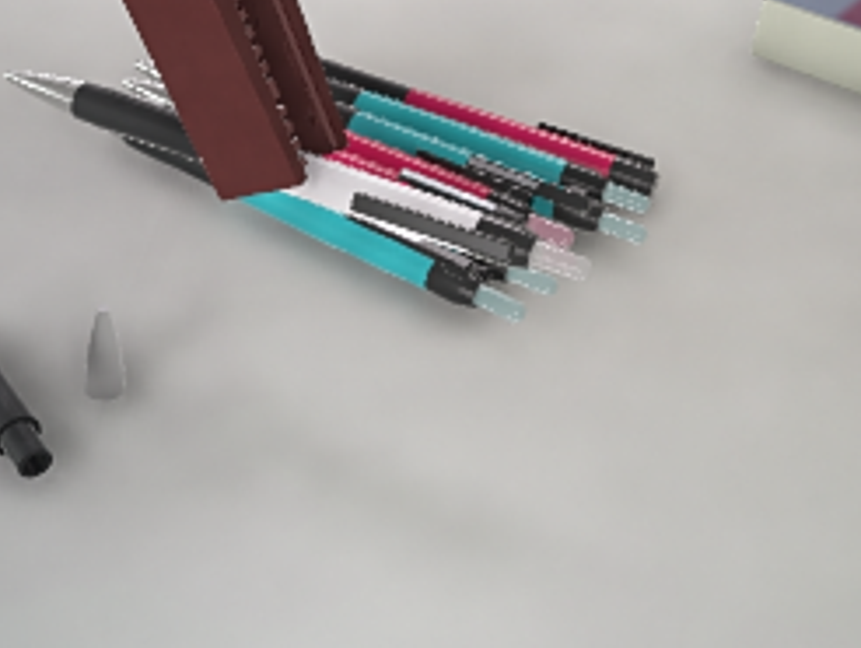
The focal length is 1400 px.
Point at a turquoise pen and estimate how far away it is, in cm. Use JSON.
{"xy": [393, 134], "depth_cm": 39.4}
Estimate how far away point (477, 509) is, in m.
0.285
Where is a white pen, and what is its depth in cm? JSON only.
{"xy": [330, 190], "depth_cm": 30.2}
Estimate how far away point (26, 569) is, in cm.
25.7
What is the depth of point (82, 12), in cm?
45.6
